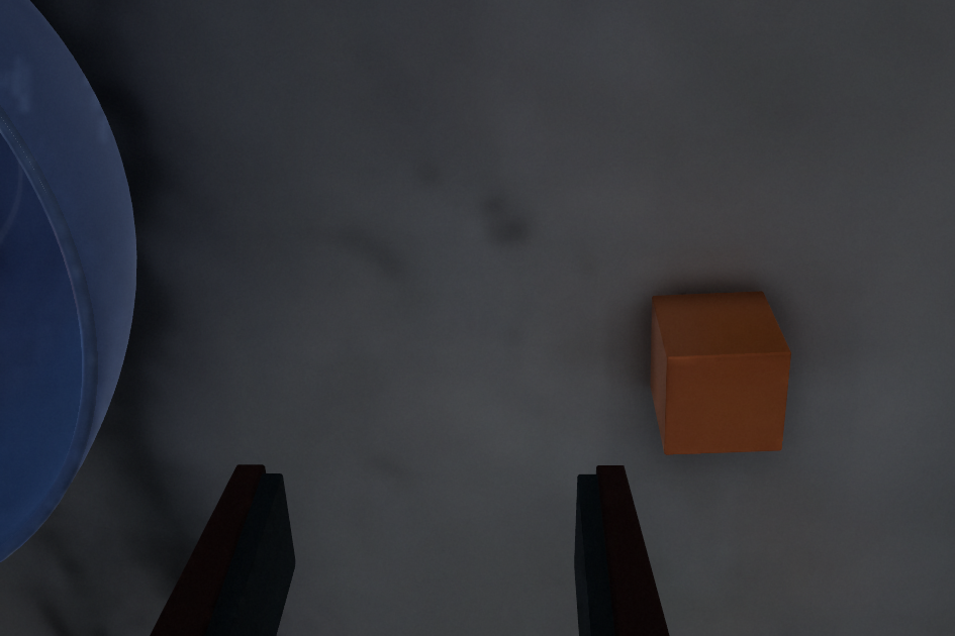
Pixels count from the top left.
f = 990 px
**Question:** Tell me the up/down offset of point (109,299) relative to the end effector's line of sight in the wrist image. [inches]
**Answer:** Jog 1.0 inches up.

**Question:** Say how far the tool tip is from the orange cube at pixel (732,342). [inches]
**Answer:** roughly 3.6 inches

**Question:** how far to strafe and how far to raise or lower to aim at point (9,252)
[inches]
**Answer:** Jog 4.2 inches to the left and 0.2 inches up.

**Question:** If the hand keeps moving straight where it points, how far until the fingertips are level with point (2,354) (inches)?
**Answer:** Still 3.0 inches.

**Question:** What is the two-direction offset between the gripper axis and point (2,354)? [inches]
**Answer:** The alignment correction needed for point (2,354) in the tool frame is 4.3 inches to the left and 0.7 inches down.

